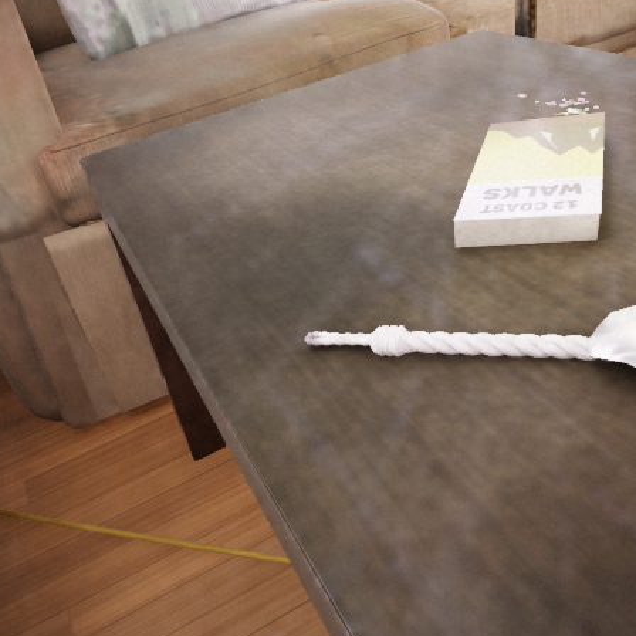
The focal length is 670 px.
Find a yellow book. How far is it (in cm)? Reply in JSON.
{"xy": [516, 203], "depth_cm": 43.7}
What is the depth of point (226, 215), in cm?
55.5
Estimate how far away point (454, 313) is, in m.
0.386
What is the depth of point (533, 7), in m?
0.823
